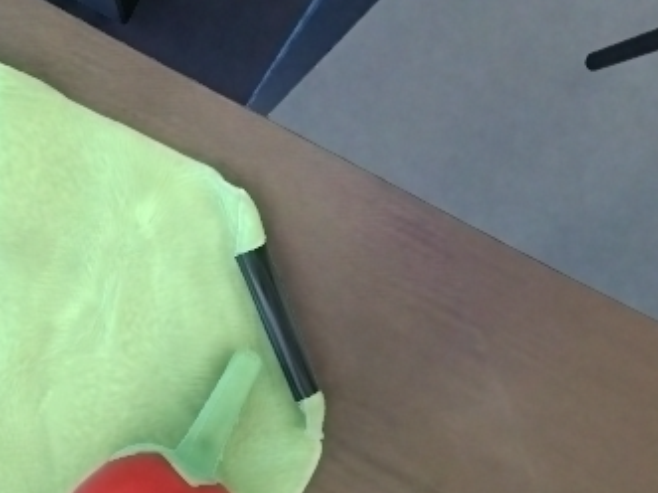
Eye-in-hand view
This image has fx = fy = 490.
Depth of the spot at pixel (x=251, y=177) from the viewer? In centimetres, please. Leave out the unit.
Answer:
15.7
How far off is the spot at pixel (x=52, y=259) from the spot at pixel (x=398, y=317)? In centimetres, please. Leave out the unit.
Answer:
11.4
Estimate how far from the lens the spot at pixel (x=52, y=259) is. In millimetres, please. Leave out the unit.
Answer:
138
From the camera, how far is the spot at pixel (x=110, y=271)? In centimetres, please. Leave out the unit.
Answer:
14.4
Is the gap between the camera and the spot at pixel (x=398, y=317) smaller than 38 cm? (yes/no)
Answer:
Yes
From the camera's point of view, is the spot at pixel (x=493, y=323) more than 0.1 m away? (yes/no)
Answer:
Yes
